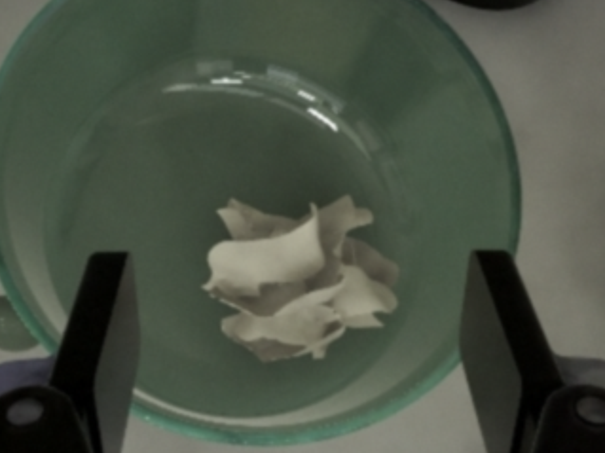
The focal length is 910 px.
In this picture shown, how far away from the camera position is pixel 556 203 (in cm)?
33.5

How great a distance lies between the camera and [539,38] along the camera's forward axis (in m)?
0.36

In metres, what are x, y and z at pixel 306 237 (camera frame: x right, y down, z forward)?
(0.001, 0.003, 0.244)

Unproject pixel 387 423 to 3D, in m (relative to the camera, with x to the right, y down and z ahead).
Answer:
(0.028, 0.064, 0.296)

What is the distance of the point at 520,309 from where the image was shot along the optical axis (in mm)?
136

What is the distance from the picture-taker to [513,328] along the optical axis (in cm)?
13.2

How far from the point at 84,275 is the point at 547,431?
74mm

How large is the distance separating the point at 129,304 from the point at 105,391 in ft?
0.08

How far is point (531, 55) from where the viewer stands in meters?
0.35

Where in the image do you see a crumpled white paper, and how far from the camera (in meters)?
[285, 258], 0.248 meters

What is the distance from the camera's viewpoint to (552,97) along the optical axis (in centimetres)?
35.0

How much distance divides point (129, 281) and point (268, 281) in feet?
0.34

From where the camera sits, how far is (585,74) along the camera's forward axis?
35.6 centimetres

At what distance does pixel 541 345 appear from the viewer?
129 millimetres

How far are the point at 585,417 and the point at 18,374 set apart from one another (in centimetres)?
7.6
